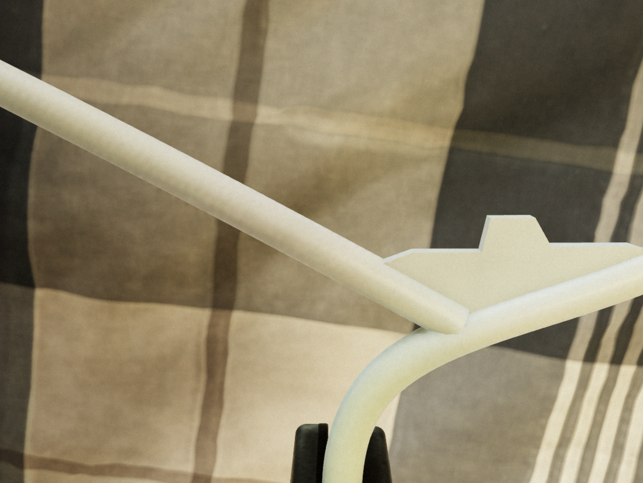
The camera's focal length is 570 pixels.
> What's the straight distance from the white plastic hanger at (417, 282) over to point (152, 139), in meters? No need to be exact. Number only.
0.05
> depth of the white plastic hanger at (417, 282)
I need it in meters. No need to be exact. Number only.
0.09
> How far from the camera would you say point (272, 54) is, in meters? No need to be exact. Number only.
0.21
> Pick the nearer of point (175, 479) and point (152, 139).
point (152, 139)
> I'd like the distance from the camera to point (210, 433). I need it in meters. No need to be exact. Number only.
0.24
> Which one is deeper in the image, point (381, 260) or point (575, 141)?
point (575, 141)
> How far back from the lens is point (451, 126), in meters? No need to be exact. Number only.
0.21
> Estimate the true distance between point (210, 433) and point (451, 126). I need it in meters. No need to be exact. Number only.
0.15
